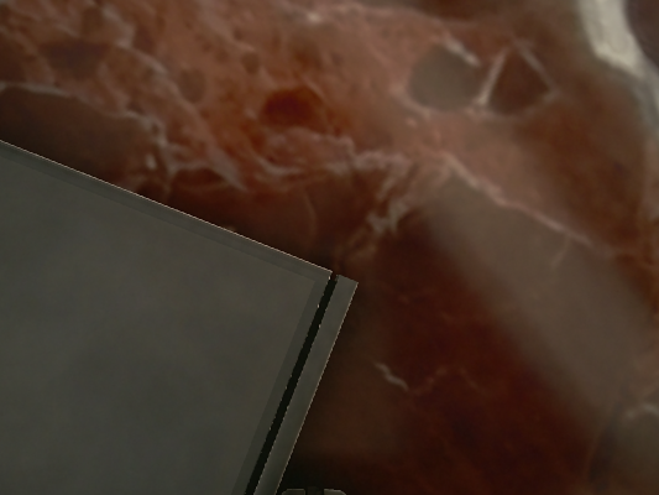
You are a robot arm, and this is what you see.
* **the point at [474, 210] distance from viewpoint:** 4 inches
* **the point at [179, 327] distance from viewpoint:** 3 inches
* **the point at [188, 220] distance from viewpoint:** 3 inches
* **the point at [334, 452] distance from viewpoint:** 4 inches
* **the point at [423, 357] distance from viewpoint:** 4 inches
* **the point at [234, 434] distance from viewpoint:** 3 inches
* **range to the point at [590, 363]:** 4 inches
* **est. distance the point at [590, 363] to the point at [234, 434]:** 2 inches
